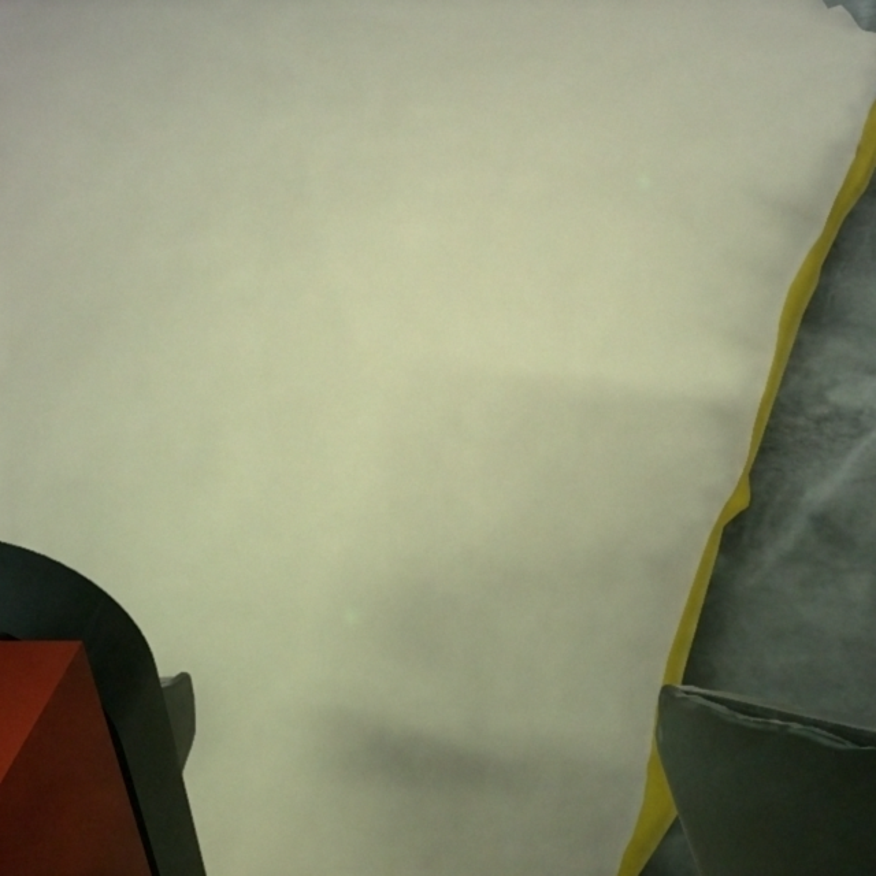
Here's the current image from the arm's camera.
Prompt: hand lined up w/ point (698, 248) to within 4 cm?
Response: No

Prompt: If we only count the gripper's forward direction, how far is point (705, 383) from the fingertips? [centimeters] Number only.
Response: 10.6

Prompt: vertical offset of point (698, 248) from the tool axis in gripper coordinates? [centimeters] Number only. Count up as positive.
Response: 4.0

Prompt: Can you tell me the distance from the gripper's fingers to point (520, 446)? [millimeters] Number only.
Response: 90

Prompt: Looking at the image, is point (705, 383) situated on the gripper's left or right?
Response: right

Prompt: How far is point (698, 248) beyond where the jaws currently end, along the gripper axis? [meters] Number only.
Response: 0.134

